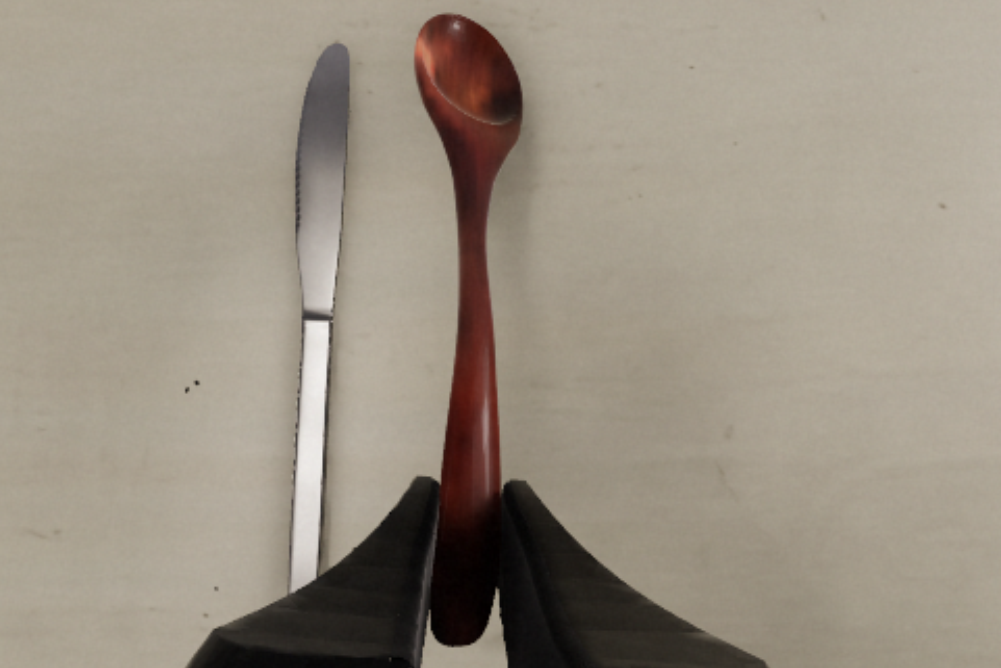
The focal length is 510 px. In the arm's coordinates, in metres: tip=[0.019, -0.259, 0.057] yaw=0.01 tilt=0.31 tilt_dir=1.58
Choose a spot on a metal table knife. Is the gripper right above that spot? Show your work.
Metal table knife: at (317, 275)
Going straight down, the gripper lands at: (462, 459)
Gap right in the picture ≈ -0.058 m
Gap up in the picture ≈ 0.067 m
Picture right, in the arm's axes = (cos(yaw), sin(yaw)) = (cos(0.01), sin(0.01)) = (1.000, 0.010)
Picture up, in the arm's axes = (-sin(yaw), cos(yaw)) = (-0.010, 1.000)
Move = gap right × picture right + gap up × picture up = -0.058 × (1.000, 0.010) + 0.067 × (-0.010, 1.000) = (-0.059, 0.066) m
New position = tip + move = (0.019, -0.259) + (-0.059, 0.066) = (-0.040, -0.193) m
Length of the move = √((-0.059)² + 0.066²) = 0.089 m
Lined up (within 0.02 m)? 0.089 ≥ 0.02, so no
